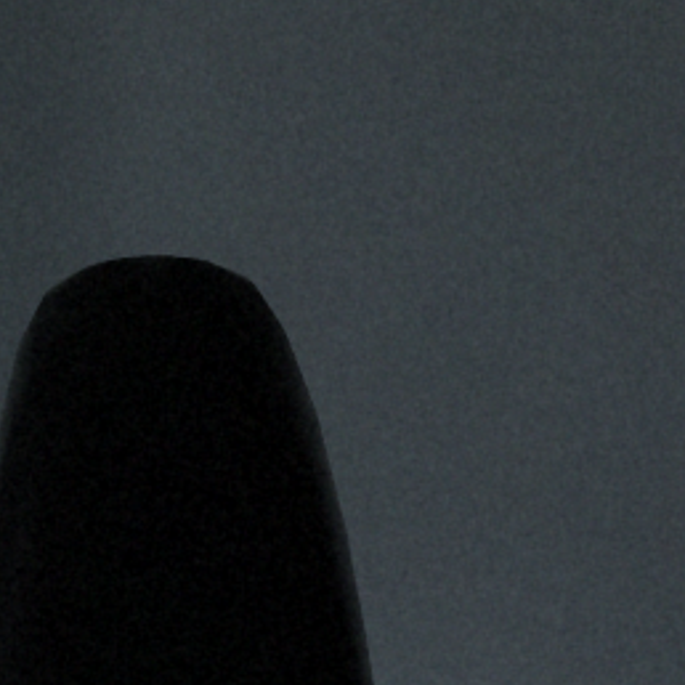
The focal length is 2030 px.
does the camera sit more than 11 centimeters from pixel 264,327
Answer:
no
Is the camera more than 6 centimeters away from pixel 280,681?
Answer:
yes
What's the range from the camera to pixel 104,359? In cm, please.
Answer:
6.9 centimeters
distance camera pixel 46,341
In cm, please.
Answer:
7.1 centimeters
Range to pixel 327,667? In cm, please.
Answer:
7.2 centimeters
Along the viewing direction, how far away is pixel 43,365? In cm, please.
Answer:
7.0 centimeters
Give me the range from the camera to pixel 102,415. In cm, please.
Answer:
6.9 centimeters
